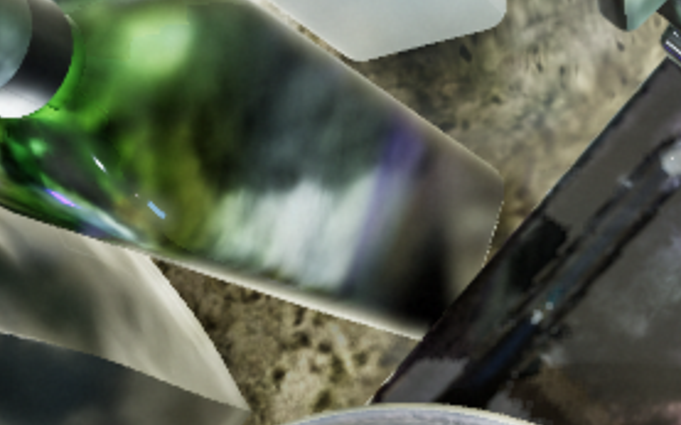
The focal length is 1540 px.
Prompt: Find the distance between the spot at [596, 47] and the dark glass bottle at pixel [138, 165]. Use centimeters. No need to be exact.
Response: Roughly 26 centimeters

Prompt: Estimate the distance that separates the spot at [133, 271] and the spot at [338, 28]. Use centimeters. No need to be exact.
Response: Roughly 12 centimeters

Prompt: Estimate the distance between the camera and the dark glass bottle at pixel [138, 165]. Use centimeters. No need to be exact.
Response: Roughly 40 centimeters

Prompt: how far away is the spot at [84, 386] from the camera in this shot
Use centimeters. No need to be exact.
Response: Roughly 53 centimeters

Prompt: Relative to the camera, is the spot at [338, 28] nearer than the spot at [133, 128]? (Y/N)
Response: N

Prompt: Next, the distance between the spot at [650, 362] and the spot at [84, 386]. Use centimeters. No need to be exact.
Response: Roughly 19 centimeters

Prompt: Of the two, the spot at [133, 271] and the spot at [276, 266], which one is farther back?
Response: The spot at [133, 271]

